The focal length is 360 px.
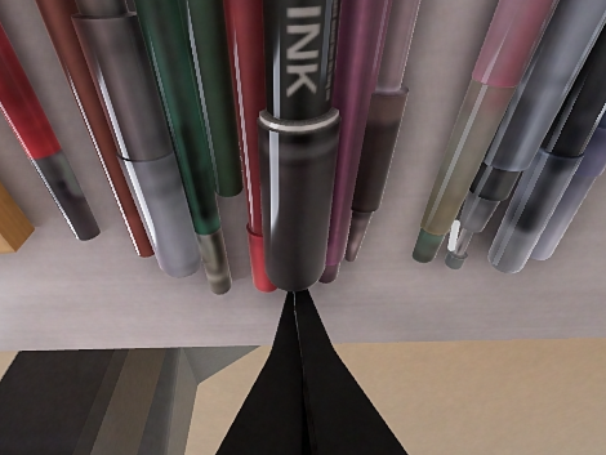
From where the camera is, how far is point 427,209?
105 millimetres

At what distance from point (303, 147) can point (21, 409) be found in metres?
0.408

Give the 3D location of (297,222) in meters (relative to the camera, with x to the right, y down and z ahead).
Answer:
(-0.002, -0.002, 0.088)

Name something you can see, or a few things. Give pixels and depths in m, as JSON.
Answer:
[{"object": "green pencil", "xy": [205, 17], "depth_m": 0.063}]

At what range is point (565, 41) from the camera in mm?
68

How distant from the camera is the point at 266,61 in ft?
0.225

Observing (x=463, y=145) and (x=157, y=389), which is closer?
(x=463, y=145)

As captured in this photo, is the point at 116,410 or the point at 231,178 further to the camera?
the point at 116,410

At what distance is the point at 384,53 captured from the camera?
7.2 cm

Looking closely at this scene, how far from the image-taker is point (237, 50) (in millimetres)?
68

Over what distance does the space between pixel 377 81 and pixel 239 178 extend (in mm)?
42

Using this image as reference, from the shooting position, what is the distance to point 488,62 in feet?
0.242

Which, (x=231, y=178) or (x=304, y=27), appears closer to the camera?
(x=304, y=27)

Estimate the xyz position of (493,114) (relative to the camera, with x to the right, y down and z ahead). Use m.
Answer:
(0.042, -0.026, 0.080)

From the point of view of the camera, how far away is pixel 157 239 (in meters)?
0.096

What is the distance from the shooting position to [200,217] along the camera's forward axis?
0.096 metres

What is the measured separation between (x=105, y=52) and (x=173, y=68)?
0.042 ft

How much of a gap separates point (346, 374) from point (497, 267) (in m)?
0.060
